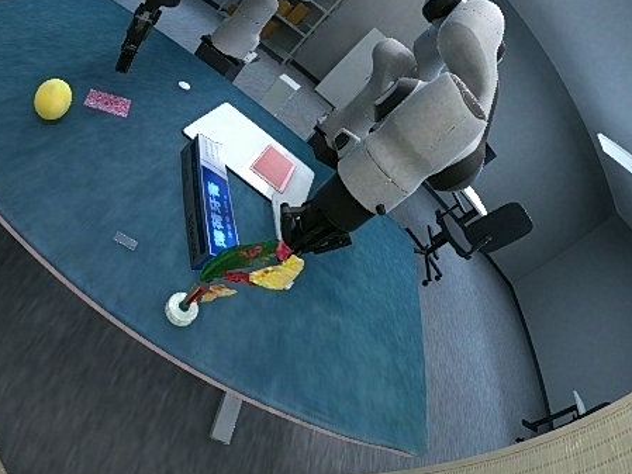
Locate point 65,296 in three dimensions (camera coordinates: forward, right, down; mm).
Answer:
(783, -830, 192)

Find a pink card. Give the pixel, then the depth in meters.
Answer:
(102, 100), 0.423 meters

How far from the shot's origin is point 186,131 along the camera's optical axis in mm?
530

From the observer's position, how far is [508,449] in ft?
2.217

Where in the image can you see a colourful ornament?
(179, 314)

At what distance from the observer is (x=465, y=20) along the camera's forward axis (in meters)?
0.387

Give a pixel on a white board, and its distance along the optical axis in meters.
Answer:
[237,137], 0.633 meters

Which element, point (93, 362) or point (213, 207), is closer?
point (213, 207)

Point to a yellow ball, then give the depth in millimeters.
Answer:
(55, 106), 305 millimeters

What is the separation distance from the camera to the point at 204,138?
1.603 ft

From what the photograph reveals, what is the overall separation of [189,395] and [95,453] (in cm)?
39.3

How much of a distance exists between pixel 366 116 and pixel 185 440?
3.937 ft

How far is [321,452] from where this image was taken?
108.1 cm

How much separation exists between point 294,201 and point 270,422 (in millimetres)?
888

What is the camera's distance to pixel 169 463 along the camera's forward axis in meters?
0.711

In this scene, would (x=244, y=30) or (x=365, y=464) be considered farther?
(x=365, y=464)

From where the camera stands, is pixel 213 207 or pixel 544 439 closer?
pixel 213 207

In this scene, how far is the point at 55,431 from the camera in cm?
53.4

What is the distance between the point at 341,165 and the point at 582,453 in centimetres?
95.2

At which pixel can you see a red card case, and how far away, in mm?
[277, 163], 666 mm

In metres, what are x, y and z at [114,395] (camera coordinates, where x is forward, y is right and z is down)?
(0.731, -0.623, 0.487)

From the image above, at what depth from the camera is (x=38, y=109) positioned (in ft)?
0.961
